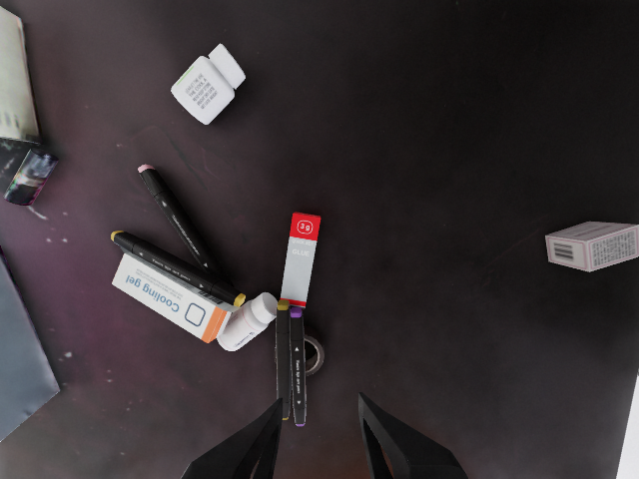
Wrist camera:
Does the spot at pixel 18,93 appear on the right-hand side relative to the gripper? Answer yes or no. No
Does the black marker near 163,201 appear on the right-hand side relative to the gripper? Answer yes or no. No
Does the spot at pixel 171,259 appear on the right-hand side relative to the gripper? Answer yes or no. No
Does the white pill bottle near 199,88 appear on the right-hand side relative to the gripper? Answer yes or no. No
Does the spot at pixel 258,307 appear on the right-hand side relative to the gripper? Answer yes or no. No
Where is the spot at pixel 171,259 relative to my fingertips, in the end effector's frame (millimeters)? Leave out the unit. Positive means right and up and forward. [-147, 98, 51]
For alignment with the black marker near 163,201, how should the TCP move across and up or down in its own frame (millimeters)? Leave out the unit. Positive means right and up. [-152, 155]
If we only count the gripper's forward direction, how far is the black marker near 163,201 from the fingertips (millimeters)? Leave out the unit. 45
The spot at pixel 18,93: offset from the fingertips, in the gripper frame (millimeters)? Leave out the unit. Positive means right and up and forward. [-269, 248, 27]
